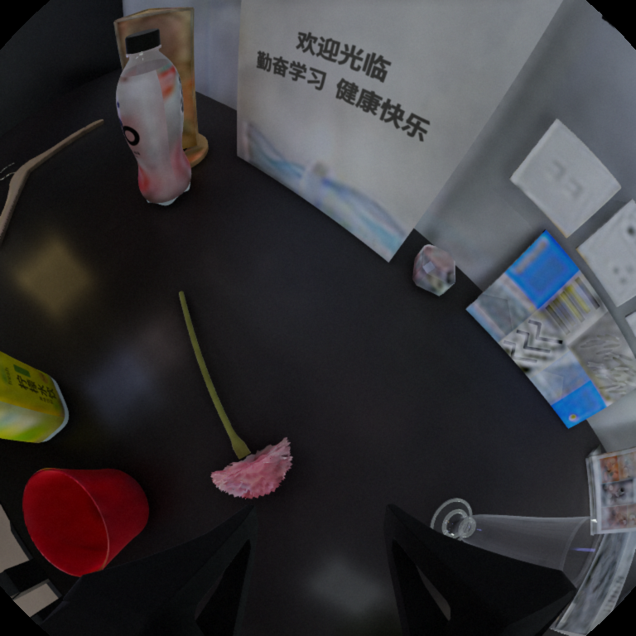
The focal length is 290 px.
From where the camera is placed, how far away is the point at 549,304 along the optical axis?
24.4 cm

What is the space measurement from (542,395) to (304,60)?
0.466m

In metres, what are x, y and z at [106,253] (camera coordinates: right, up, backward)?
(-0.237, 0.072, -0.254)

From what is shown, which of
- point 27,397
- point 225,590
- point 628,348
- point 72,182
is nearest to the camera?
point 225,590

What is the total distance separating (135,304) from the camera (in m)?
0.241

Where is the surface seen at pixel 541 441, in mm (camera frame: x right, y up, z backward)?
(282, -157, -261)

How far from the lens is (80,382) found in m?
0.199

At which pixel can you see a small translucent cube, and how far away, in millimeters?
(434,268), 279 millimeters

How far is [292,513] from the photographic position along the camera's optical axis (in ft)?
0.644

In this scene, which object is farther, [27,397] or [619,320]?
[619,320]

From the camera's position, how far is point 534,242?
0.752ft

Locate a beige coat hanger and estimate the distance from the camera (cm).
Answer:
(53, 150), 29.8 cm

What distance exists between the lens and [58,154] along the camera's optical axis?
12.03 inches

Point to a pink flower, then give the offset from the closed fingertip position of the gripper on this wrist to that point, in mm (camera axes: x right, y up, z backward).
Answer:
(248, 477), offset (-46, -24, -68)

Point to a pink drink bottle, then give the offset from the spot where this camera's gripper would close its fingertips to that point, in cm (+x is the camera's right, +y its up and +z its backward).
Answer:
[136,100], offset (-15.9, 26.7, -6.9)

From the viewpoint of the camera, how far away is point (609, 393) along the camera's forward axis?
221mm

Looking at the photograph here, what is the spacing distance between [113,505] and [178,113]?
1.071ft

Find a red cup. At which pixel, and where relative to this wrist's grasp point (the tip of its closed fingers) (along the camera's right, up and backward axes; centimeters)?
(84,528), offset (-18.4, -8.6, -3.2)

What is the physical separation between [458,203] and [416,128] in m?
0.125

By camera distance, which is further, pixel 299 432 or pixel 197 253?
pixel 197 253

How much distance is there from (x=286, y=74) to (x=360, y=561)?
45.6 centimetres

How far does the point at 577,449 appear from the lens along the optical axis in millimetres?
266
